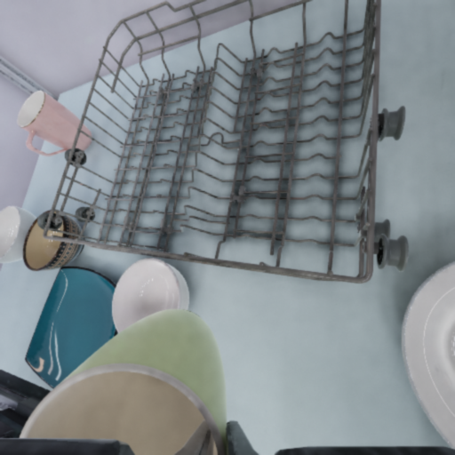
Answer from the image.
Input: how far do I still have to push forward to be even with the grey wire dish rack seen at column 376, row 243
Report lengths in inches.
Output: approximately 3.6 in
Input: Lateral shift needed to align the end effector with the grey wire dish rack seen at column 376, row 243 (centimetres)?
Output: right by 12.6 cm
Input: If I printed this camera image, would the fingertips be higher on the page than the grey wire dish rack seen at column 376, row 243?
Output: no
